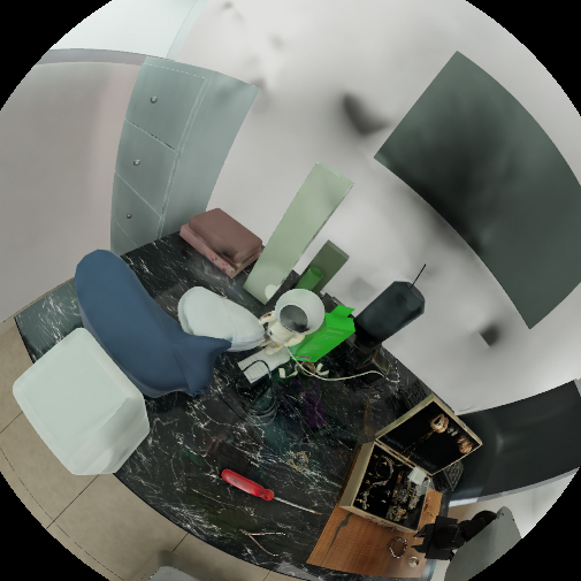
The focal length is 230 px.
How far into the scene is the white storage container @ (82, 380), counting from the camera?
Answer: 14.3 cm.
which one is more distant the jewelry box lid @ (433, 451) or point (389, 420)
Answer: Point (389, 420).
What's the camera's distance to the tall pale green box @ (318, 191)?
Answer: 43.3 cm.
Which is closer: the brown mat @ (345, 547), the dark grey cylinder @ (391, 310)?
Answer: The brown mat.
Tell me the distance from the viewpoint to the beige jewelry box @ (373, 511).
Answer: 33.7 cm.
So how much further back is point (376, 496) than the blue bag @ (170, 359), then?
Answer: 5.4 cm.
What depth would a depth sensor at the camera report for point (213, 275)?
Answer: 61.2 cm.
From where this photo was taken, how far away is point (170, 299)?
Answer: 49.6 cm.
